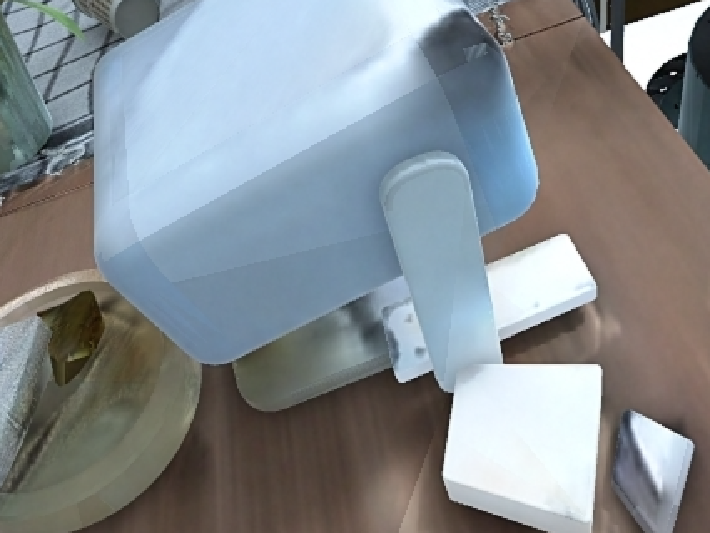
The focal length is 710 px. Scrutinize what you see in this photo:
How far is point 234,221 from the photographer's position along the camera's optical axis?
0.264 meters

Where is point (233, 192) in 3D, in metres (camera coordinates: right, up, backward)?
(-0.045, 0.027, -0.260)

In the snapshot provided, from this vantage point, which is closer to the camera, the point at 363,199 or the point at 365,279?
the point at 363,199

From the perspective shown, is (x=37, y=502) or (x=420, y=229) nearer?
(x=420, y=229)

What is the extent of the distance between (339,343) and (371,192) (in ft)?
0.482

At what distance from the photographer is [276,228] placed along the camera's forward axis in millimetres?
271

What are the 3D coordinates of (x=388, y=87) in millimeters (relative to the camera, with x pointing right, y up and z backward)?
(12, 64, -253)

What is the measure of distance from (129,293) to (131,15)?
52.4 cm

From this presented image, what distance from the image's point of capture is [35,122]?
625 millimetres

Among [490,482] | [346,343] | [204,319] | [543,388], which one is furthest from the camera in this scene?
[346,343]

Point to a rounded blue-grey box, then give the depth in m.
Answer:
(256,213), 0.264 m

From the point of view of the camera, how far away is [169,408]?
1.248 ft

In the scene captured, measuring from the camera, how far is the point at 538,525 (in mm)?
323

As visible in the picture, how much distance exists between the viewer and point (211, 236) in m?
0.266

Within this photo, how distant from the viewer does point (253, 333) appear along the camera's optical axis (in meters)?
0.311

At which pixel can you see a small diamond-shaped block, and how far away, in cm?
(650, 446), 32.8 cm

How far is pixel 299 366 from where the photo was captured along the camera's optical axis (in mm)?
396

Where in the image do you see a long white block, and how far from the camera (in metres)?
(522, 278), 0.391 metres

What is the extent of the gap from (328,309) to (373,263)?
0.107 ft
